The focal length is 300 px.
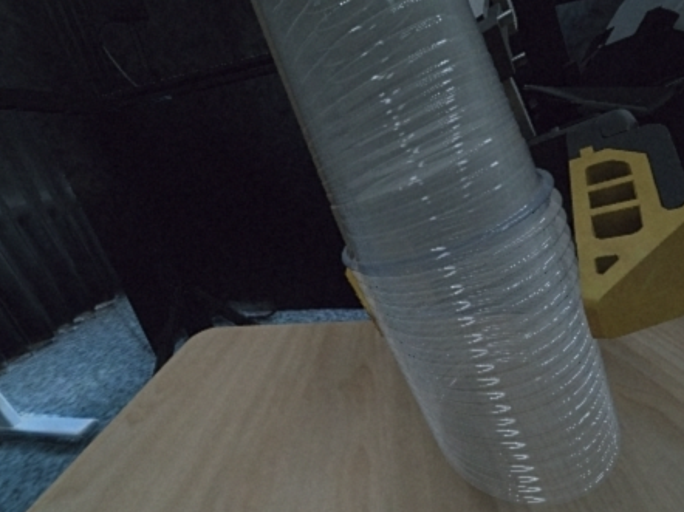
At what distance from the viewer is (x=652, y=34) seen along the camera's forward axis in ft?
0.549

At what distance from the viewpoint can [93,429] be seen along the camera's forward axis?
0.971 meters

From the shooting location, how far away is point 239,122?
46.73 inches

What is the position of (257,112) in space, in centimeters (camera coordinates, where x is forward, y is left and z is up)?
(114.2, 32.3, 53.8)

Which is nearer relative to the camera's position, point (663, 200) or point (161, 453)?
point (663, 200)

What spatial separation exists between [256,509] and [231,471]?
3.0 centimetres

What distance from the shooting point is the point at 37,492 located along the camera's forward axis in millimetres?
814

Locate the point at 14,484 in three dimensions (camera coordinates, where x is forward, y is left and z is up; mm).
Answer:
(847, 948, -664)

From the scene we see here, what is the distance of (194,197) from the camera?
137.3 cm

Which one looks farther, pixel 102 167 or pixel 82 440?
pixel 102 167

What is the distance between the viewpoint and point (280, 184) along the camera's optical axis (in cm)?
124.2

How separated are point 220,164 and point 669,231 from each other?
4.519 feet

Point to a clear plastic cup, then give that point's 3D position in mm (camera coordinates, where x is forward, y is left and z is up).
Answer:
(392,88), at (68, -11, 37)

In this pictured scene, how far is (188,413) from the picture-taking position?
0.217 metres

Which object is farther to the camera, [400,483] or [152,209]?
[152,209]

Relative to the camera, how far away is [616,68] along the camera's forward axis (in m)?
0.187

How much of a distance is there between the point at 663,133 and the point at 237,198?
1.354 m

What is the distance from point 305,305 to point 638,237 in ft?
4.701
